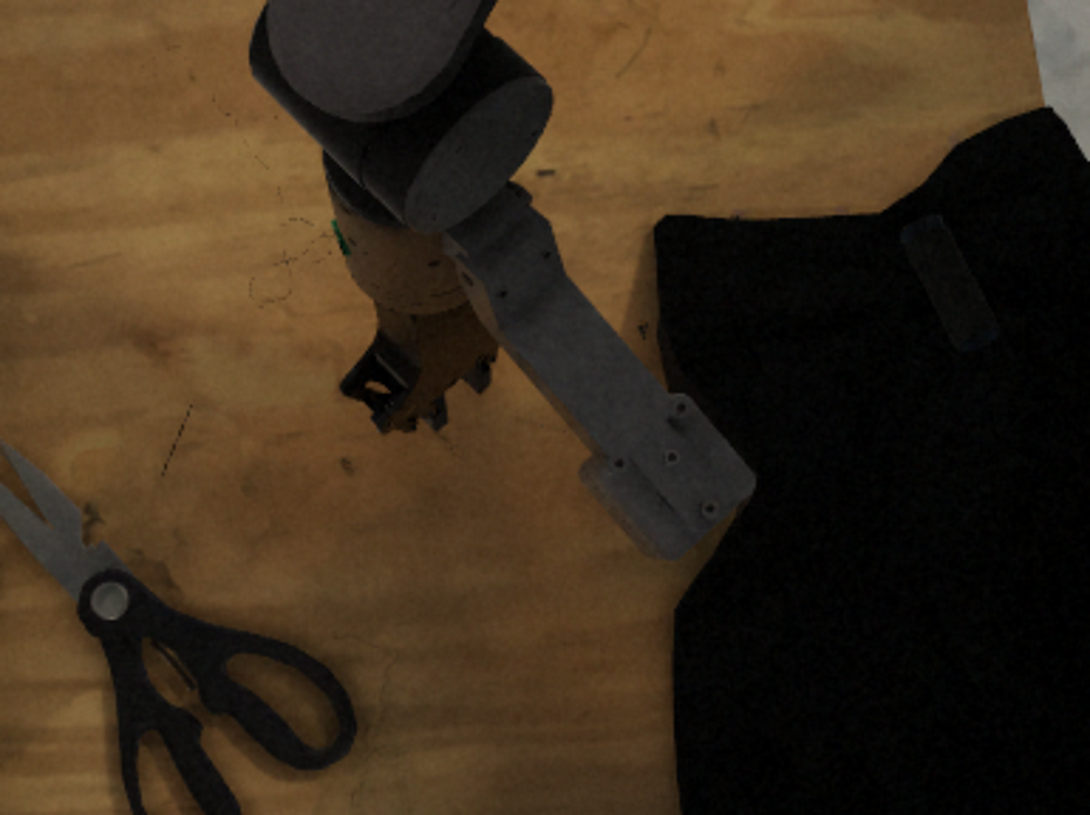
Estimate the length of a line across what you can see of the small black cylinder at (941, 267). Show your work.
Actual size ≈ 6.1 cm
Edge pixels: (916, 220), (982, 345)
Size in the image = √((982 − 916)² + (345 − 220)²) = 141 px
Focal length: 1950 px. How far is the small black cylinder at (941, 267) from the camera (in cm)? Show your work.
Depth = focal length × actual size ÷ size in the image = 1950 × 6.1 ÷ 141 = 84.4 cm
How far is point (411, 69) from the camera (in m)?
0.524
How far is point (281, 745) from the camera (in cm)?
82.9
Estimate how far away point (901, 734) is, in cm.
81.0
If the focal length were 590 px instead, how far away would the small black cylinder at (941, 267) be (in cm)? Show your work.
Depth = focal length × actual size ÷ size in the image = 590 × 6.1 ÷ 141 = 25.5 cm
